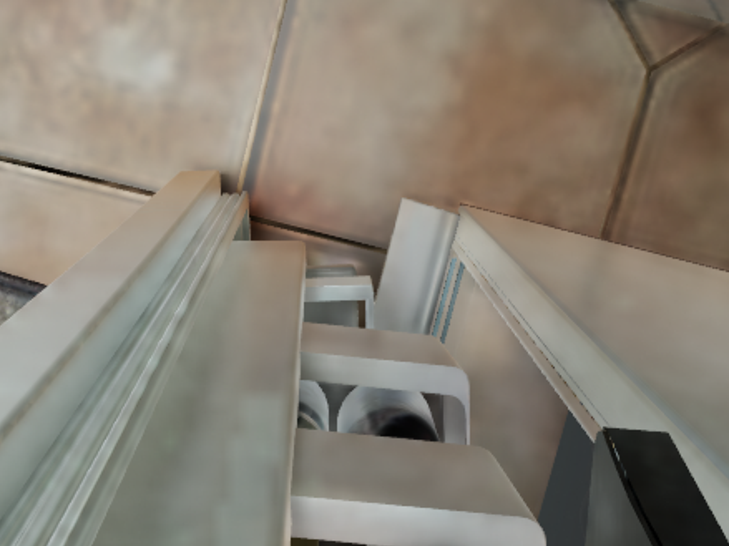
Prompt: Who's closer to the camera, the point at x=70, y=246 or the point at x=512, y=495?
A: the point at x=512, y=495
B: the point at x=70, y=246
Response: A

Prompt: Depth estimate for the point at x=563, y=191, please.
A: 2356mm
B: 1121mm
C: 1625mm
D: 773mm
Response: B

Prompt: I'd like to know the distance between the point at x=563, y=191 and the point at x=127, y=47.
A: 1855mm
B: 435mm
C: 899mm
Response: B

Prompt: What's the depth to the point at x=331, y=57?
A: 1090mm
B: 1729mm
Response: A

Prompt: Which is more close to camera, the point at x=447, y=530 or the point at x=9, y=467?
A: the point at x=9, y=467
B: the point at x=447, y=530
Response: A

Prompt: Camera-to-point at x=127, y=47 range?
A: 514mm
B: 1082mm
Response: B

